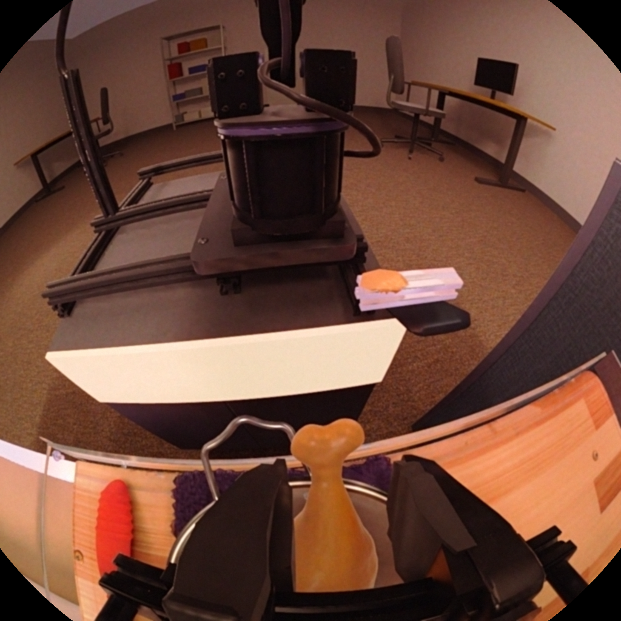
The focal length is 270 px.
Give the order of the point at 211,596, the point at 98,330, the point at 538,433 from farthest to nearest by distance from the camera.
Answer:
1. the point at 98,330
2. the point at 538,433
3. the point at 211,596

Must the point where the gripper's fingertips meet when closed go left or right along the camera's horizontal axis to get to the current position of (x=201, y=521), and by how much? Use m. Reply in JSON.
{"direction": "left", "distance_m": 0.030}

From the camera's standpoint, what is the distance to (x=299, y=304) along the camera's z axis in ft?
0.787

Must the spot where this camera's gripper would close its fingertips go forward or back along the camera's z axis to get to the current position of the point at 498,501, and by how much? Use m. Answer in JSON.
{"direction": "forward", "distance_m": 0.026}

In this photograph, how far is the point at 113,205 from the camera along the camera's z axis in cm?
28.3

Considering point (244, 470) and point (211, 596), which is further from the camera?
point (244, 470)

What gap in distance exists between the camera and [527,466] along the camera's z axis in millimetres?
101

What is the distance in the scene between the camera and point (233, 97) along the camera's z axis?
0.132m

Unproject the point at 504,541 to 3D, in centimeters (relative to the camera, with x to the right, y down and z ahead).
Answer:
(3.5, 4.1, 2.6)

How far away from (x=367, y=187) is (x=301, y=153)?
5.067ft

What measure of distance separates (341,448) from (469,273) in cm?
116.0

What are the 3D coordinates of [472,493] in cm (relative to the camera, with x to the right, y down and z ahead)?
(3.7, 4.1, 4.3)

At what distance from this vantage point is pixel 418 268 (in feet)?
3.311

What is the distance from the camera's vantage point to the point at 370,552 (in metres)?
0.061

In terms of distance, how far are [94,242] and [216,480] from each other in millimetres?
380

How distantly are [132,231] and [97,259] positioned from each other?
7.4 centimetres

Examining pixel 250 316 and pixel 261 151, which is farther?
pixel 250 316

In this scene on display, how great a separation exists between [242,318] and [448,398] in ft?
1.419

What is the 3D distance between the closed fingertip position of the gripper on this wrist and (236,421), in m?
0.044

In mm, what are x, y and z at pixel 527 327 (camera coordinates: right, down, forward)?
(284, 23, 273)

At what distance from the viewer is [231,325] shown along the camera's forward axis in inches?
8.84

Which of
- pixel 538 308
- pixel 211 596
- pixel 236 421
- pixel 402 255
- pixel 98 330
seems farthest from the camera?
pixel 402 255

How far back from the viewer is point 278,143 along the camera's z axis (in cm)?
13.9

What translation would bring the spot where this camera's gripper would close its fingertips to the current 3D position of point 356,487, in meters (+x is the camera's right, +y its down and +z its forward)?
(0.006, 0.005, 0.008)

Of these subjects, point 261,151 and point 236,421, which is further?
point 261,151

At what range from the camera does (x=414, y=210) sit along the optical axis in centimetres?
133.4
